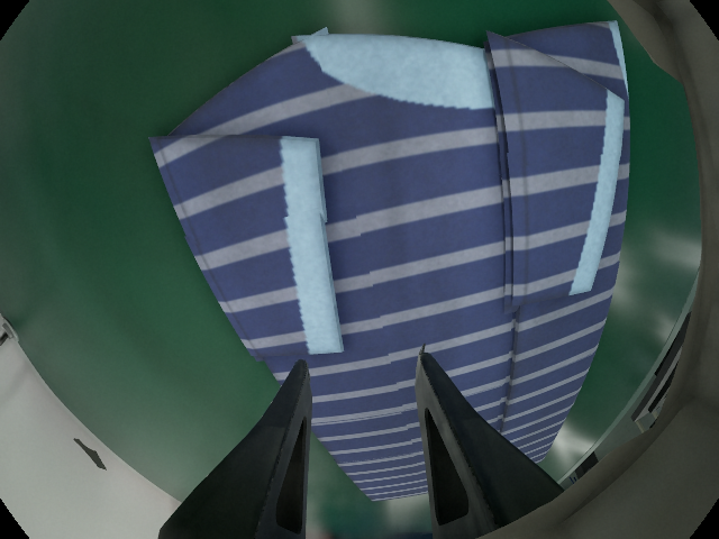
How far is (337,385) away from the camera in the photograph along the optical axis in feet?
0.556

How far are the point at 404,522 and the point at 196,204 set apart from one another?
59.4 cm

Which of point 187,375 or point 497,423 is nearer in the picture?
point 187,375

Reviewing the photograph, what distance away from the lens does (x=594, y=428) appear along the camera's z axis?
256 millimetres

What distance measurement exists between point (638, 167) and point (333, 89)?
0.560ft

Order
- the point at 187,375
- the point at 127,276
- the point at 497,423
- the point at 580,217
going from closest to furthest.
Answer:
the point at 580,217, the point at 127,276, the point at 187,375, the point at 497,423

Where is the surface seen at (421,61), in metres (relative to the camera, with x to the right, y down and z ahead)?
(0.023, -0.077, 0.088)

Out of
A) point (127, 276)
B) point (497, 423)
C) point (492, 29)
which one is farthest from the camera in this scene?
point (497, 423)

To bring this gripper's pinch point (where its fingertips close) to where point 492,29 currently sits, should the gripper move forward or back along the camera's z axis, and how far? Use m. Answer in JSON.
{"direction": "back", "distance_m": 0.020}

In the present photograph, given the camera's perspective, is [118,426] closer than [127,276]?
No

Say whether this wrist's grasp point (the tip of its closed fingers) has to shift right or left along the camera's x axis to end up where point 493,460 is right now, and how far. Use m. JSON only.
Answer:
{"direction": "right", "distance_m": 0.028}

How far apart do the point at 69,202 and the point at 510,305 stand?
0.262 m

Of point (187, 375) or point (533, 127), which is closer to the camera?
point (533, 127)

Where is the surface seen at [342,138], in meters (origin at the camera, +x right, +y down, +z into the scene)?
(-0.007, -0.049, 0.103)

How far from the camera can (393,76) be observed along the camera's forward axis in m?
0.092

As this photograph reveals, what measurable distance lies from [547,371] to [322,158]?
0.634 ft

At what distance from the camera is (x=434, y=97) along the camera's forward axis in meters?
0.095

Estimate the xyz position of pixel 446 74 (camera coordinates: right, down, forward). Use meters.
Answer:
(0.033, -0.074, 0.090)

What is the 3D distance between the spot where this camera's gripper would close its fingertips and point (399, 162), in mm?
78

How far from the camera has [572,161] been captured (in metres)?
0.096

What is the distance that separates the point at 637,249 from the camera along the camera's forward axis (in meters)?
0.132

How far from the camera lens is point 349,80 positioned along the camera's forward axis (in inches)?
3.63

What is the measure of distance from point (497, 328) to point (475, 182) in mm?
84

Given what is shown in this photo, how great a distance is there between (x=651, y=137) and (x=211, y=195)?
0.235m

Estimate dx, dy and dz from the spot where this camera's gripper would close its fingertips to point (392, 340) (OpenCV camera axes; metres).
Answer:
(0.016, 0.002, 0.049)

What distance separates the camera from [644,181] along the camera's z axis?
0.361ft

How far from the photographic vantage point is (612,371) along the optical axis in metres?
0.193
